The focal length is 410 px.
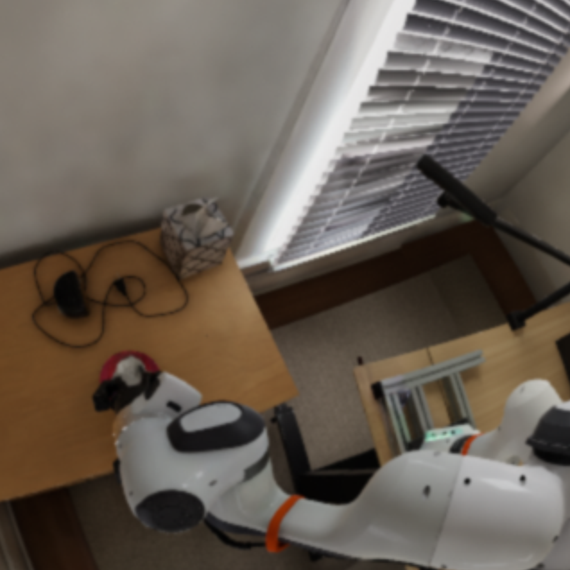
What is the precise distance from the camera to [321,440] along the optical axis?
1595mm

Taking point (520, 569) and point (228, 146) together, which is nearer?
point (520, 569)

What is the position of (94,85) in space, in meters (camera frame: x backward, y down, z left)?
(-0.535, -0.315, 0.292)

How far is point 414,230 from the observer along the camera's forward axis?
6.939 feet

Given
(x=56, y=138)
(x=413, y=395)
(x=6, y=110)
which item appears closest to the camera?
(x=6, y=110)

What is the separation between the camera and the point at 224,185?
3.201 feet

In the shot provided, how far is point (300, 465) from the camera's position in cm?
140.8

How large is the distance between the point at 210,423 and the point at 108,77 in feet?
1.729

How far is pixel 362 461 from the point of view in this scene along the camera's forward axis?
4.981 ft

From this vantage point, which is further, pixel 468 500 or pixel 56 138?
pixel 56 138

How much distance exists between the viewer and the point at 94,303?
0.797 metres

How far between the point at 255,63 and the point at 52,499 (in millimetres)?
1482

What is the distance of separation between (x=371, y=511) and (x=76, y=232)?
0.840 metres

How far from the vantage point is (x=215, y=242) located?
2.716ft

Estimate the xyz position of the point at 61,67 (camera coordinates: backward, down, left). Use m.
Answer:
(-0.474, -0.321, 0.319)

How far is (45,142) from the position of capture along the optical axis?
22.97 inches

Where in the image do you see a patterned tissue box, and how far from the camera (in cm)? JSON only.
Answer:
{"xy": [201, 239], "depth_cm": 80.6}

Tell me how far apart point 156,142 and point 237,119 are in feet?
0.562
